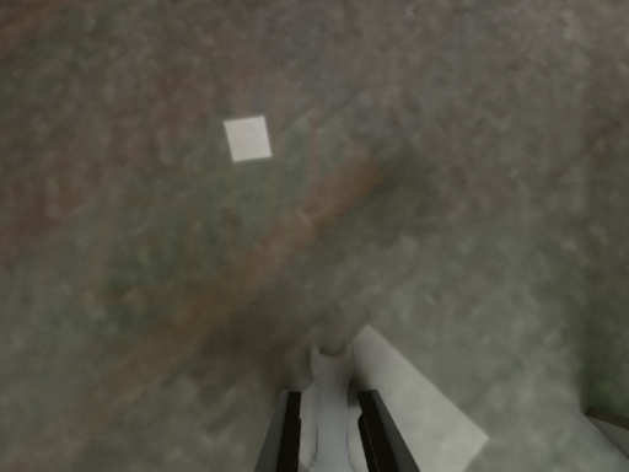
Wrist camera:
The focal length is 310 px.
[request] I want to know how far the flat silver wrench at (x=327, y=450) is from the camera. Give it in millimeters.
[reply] 189 millimeters
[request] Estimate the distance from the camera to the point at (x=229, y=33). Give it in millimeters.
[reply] 251 millimeters
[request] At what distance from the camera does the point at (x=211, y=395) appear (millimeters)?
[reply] 198 millimeters
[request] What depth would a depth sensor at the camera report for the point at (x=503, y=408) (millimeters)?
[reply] 198 millimeters
